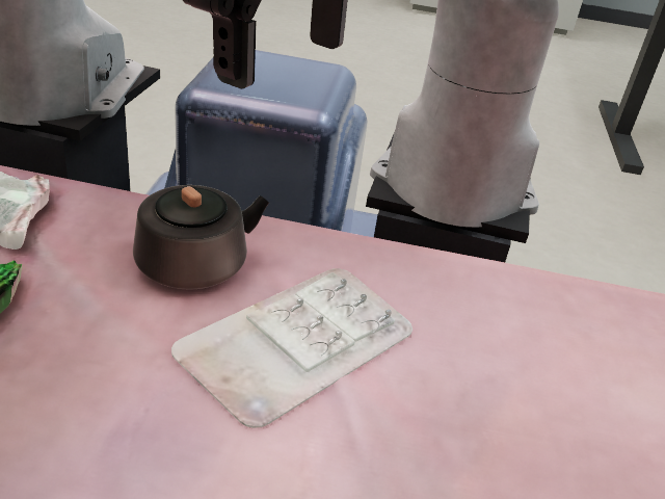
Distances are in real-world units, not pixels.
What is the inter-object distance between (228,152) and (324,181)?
126mm

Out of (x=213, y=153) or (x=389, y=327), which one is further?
(x=213, y=153)

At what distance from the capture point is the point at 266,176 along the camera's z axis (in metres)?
0.877

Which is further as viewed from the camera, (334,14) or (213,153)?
(213,153)

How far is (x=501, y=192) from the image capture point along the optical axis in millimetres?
707

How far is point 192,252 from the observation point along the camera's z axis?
564 millimetres

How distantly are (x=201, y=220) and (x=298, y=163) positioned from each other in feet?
1.005

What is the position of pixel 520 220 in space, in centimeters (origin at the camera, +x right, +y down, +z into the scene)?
(19.6, -3.0, 72.1)

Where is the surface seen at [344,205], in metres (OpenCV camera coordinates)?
(0.016, -0.060, 0.936)

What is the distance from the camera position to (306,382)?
0.516 meters

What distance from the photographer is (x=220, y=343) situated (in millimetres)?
539

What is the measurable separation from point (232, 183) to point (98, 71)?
206 mm

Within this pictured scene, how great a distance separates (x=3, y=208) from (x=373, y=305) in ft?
1.110

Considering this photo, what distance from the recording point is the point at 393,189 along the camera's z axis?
74.4 cm

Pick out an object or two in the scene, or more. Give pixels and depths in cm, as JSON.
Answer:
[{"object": "black container", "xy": [209, 267], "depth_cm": 57.6}, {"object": "black lid", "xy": [184, 200], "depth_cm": 58.5}]

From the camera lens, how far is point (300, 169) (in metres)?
0.863

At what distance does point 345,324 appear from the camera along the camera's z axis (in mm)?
566

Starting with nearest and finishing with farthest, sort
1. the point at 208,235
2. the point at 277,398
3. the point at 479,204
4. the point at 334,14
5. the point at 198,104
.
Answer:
the point at 334,14 → the point at 277,398 → the point at 208,235 → the point at 479,204 → the point at 198,104
